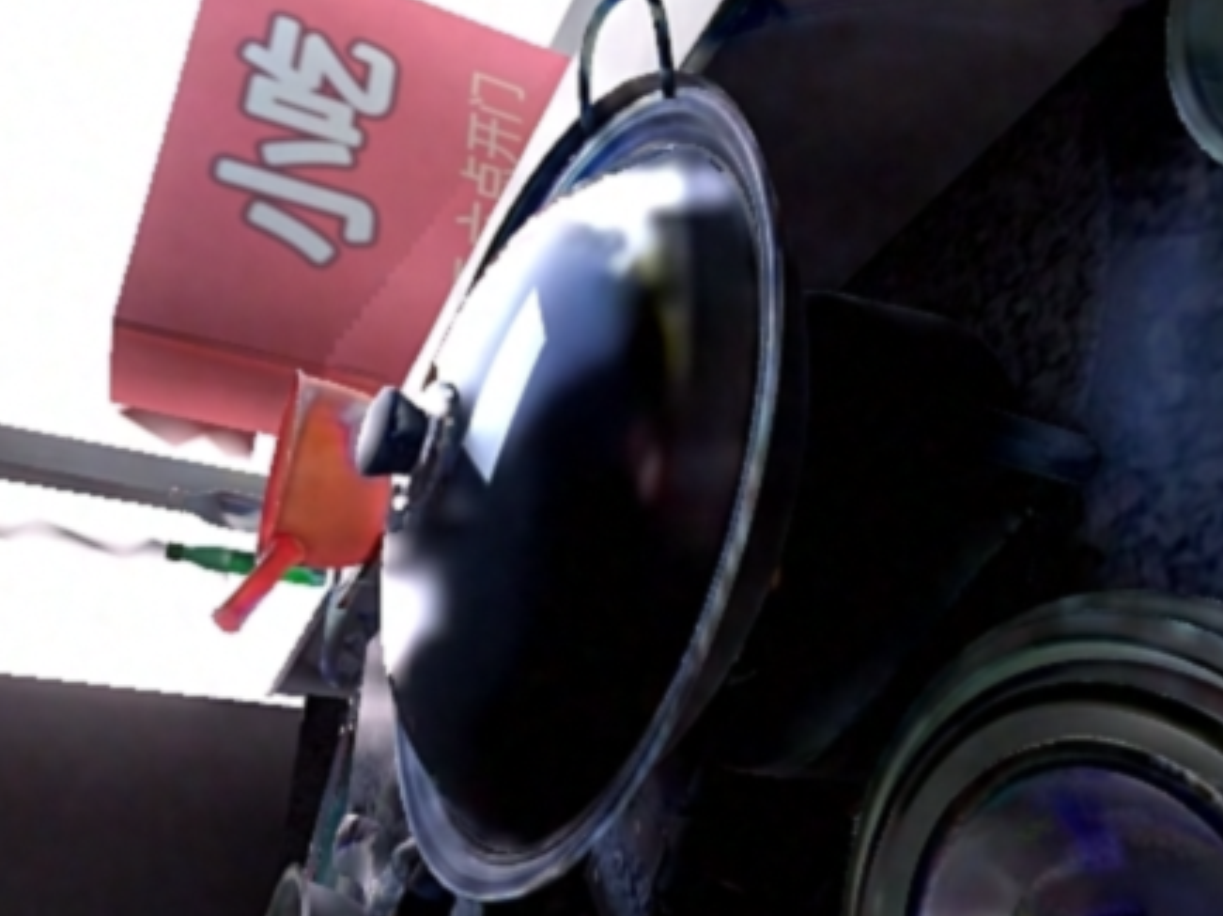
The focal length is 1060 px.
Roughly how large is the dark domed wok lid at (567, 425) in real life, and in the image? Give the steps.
Physical size ≈ 36.7 cm
Endpoints: (451, 893), (651, 93)
Apparent size = √((651 - 451)² + (893 - 93)²) = 825 px
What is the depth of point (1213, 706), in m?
0.30
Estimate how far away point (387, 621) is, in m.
0.49
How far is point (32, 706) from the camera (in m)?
1.62
